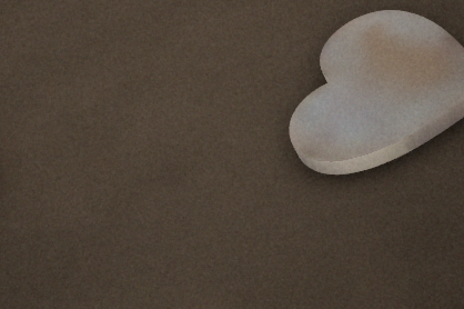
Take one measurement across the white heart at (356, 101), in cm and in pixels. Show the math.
Physical size ~ 8.1 cm
Opposite edges: (292, 143), (455, 39)
Size in the image = sqrt((455 - 292)**2 + (143 - 39)**2) = 193 px
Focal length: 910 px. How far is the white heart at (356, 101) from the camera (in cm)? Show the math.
Depth = focal length * physical size / size in the image = 910 * 8.1 / 193 = 38.2 cm
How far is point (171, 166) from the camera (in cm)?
41.3
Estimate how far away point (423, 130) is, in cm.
35.5
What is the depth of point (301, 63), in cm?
42.6
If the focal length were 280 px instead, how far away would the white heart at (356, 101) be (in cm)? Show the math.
Depth = focal length * physical size / size in the image = 280 * 8.1 / 193 = 11.8 cm
